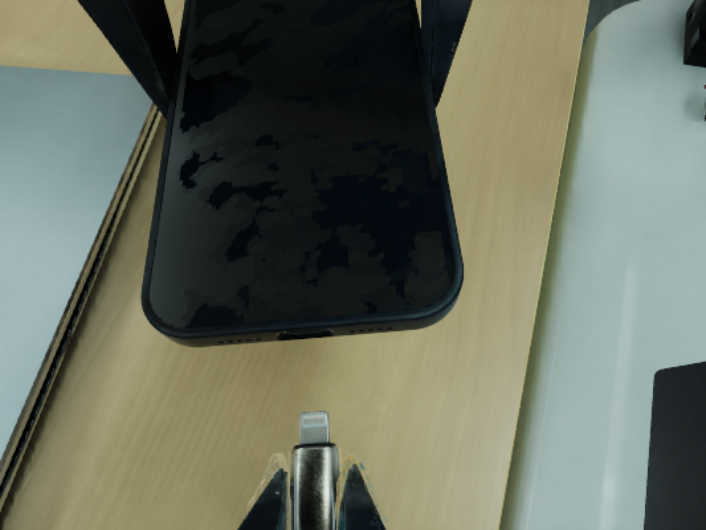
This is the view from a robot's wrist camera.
Prompt: In three-dimensional space, how far apart are pixel (201, 433) and the black rounded slab seen at (311, 104)? [centimeters] A rough figure will do.
Response: 15 cm

Prompt: Straight-line distance, pixel (704, 190) to pixel (364, 35)? [centimeters] A rough figure will do.
Response: 22 cm

Prompt: So how far away from us is the black rounded slab seen at (311, 104) in this picture? [centimeters] A rough figure will do.
Response: 15 cm

Prompt: Pixel (103, 504) or pixel (319, 215): which one is farther away from the camera?
Response: Pixel (103, 504)

Prompt: What's the range from the camera to pixel (201, 433)? [centimeters] A rough figure will do.
Response: 22 cm

Prompt: Measure the straight-line distance from pixel (337, 350) to pixel (103, 504). [centimeters] A rough figure will do.
Response: 12 cm

